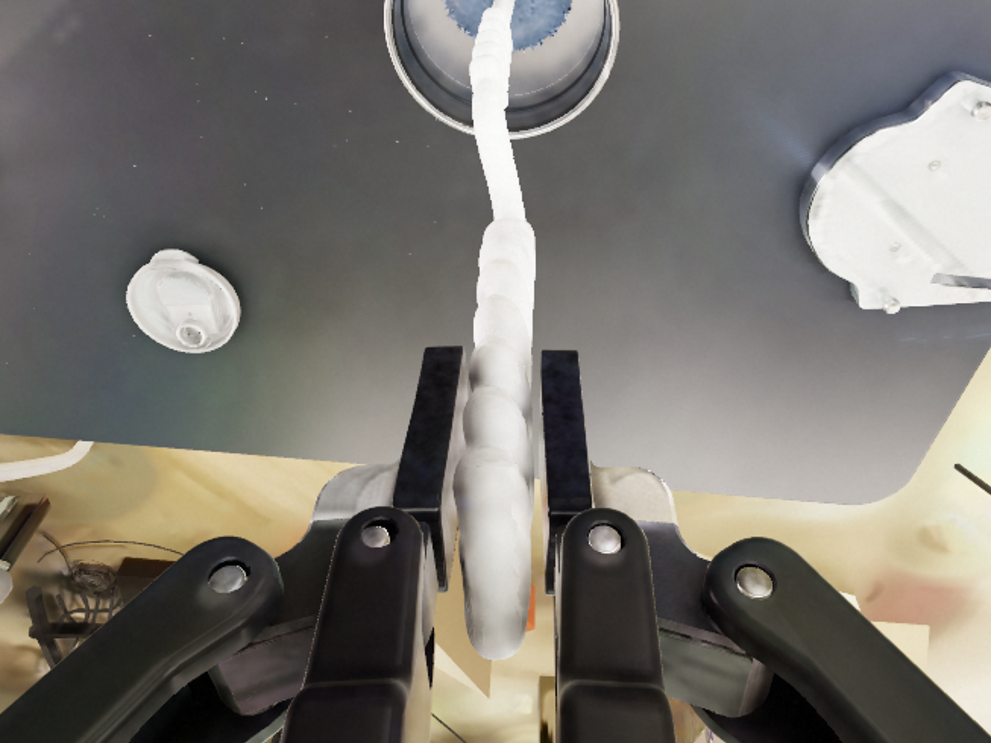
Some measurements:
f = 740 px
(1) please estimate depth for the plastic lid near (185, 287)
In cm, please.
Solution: 59.3 centimeters.
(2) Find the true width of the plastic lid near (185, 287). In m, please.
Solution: Roughly 0.086 meters.
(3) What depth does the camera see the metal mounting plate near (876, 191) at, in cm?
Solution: Roughly 53.1 centimeters.
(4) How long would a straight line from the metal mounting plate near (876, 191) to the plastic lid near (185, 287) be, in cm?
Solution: Around 53.4 centimeters, point to point.
